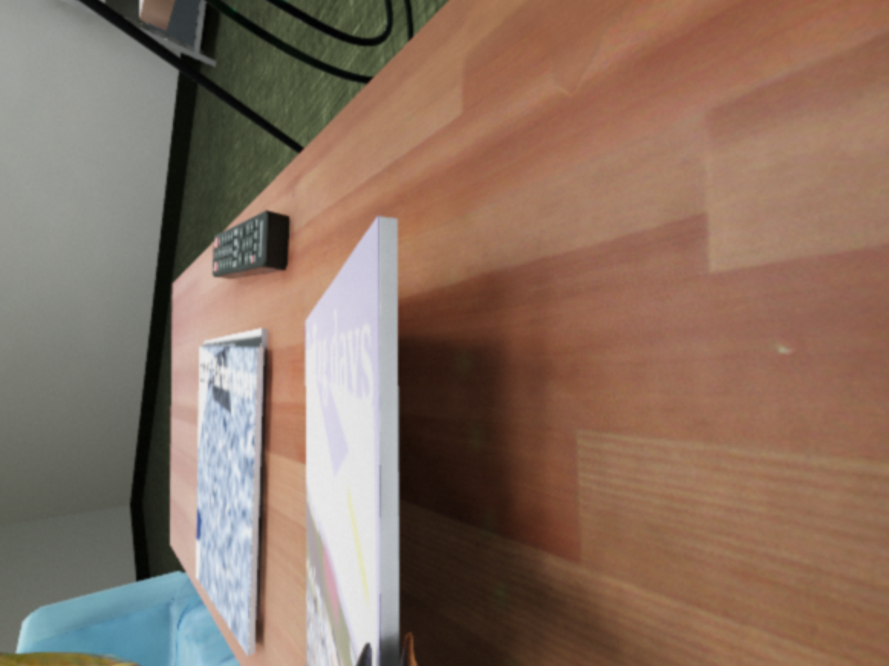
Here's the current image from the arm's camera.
Operator question: how far should I jog the arm left/right and up/down to center on the black remote control near 251,257 in centimetres?

12.9 centimetres to the left and 15.7 centimetres up to line up with the black remote control near 251,257.

Along the approach direction, how far is the black remote control near 251,257 past the fingertips in centimetres?

Roughly 23.1 centimetres.

Straight-line distance, gripper fingertips to the magazine near 221,541 in centimetres?

Estimated at 38.2 centimetres.

